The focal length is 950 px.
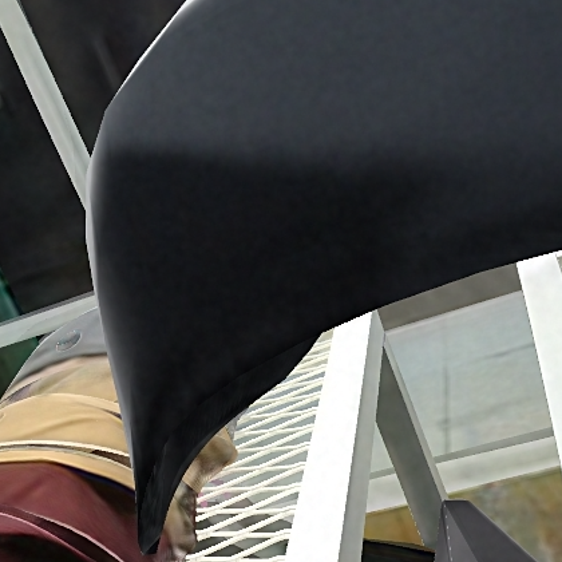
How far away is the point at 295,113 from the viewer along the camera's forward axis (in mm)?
94

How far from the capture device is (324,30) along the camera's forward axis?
3.75 inches

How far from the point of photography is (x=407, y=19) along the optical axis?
93mm

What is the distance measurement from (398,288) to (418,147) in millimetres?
14

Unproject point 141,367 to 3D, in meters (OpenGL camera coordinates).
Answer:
(-0.016, -0.010, -0.108)

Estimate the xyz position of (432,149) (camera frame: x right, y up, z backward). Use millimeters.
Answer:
(14, 13, -91)

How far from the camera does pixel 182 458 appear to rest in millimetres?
150

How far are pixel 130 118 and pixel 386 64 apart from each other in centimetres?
2.9

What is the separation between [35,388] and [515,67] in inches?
28.17

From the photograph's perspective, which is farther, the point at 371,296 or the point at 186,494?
the point at 186,494

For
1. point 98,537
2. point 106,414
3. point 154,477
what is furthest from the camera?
point 106,414

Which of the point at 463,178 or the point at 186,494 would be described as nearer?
the point at 463,178

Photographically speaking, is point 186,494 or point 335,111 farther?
point 186,494

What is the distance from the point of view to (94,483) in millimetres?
531

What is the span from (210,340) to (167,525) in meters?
0.502

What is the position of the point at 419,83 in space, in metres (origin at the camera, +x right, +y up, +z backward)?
(0.013, 0.019, -0.092)

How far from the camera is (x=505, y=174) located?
89 mm

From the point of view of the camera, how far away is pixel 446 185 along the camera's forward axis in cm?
9.0

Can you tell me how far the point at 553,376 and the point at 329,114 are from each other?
0.558 m

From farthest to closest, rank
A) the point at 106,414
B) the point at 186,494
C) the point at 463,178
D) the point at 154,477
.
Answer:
1. the point at 186,494
2. the point at 106,414
3. the point at 154,477
4. the point at 463,178

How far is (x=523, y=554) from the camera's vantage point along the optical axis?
0.090m

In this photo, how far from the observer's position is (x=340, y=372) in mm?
747
